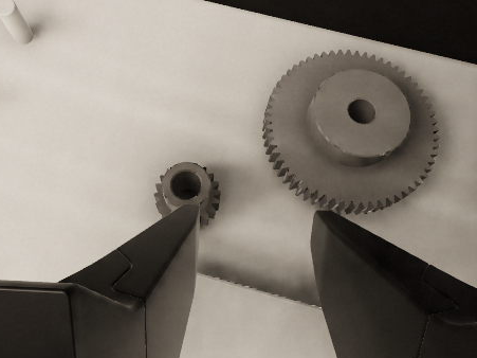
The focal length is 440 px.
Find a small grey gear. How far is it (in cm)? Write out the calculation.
Location: (175, 182)
Opposite edges: (155, 186), (219, 197)
Size in the image = √((219 − 155)² + (197 − 186)²) = 65 px
Actual size ≈ 2.3 cm
Depth = focal length × actual size ÷ size in the image = 440 × 2.3 ÷ 65 = 15.6 cm
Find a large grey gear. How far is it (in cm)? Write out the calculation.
Location: (322, 107)
Opposite edges: (266, 107), (434, 157)
Size in the image = √((434 − 266)² + (157 − 107)²) = 175 px
Actual size ≈ 6.2 cm
Depth = focal length × actual size ÷ size in the image = 440 × 6.2 ÷ 175 = 15.6 cm
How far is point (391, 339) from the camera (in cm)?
6.8
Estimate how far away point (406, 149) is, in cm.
15.6
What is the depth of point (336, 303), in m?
0.089
